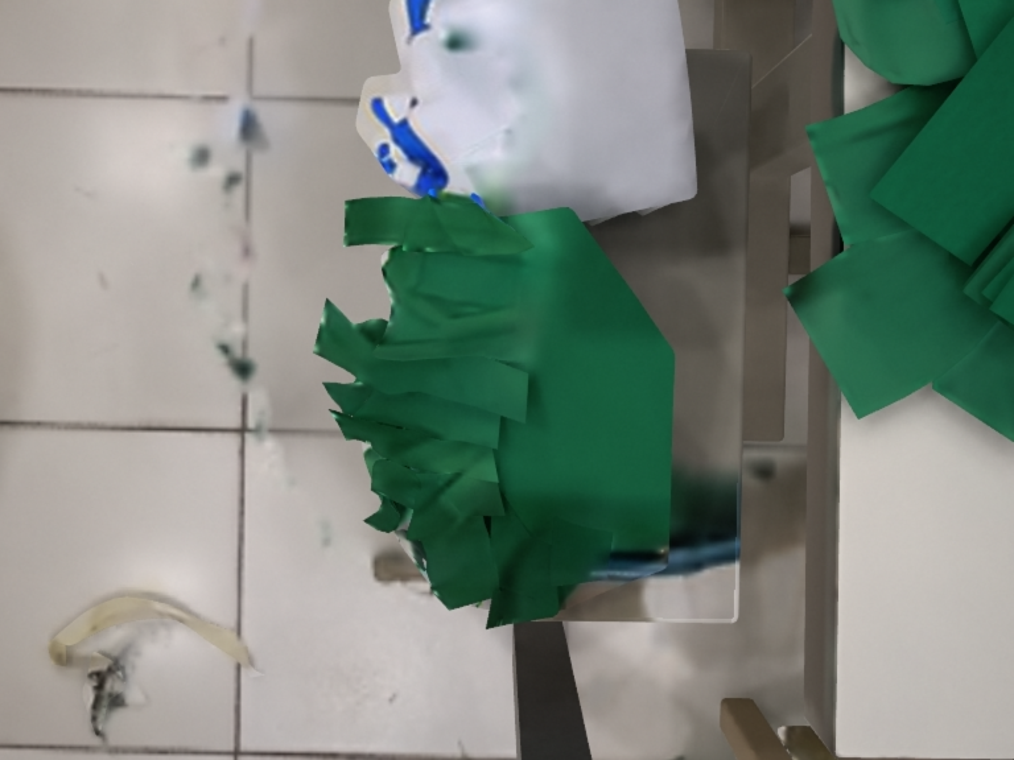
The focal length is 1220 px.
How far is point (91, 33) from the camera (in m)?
1.112
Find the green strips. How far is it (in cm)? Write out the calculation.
Pixel: (474, 483)
Endpoints: (338, 405), (673, 415)
Size in the image = sqrt((673 - 338)^2 + (415 - 405)^2) = 335 px
Physical size: about 20.8 cm
Distance from the camera = focal length * physical size / size in the image = 1220 * 20.8 / 335 = 75.7 cm
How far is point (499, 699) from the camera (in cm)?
114.8
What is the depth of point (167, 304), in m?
1.125
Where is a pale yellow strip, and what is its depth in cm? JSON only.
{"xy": [225, 636], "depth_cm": 114.1}
